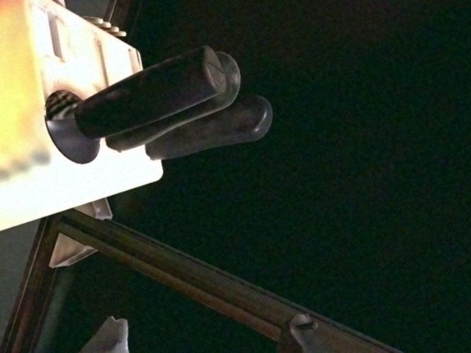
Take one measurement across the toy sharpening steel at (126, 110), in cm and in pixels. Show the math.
True size: about 5.8 cm
Endpoints: (49, 134), (225, 80)
Size in pixels = sqrt((225 - 49)^2 + (134 - 80)^2) = 184 px
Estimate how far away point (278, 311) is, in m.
0.25
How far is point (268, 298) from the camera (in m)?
0.25
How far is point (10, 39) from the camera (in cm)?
14.7
